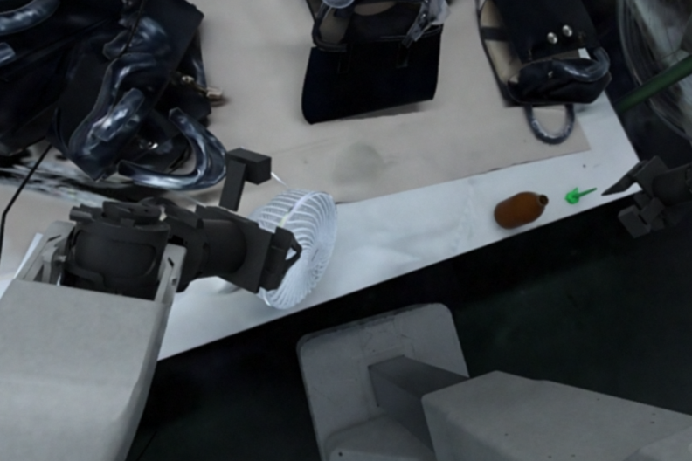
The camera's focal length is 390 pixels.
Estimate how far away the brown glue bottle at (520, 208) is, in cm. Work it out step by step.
Real size ≈ 11.5 cm
Edges: (494, 218), (548, 199)
Size in pixels = √((548 − 494)² + (218 − 199)²) = 57 px
Depth = focal length × real size ÷ size in pixels = 390 × 11.5 ÷ 57 = 78.7 cm
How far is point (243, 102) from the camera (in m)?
0.75
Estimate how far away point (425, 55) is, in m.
0.68
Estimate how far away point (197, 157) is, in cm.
62.3
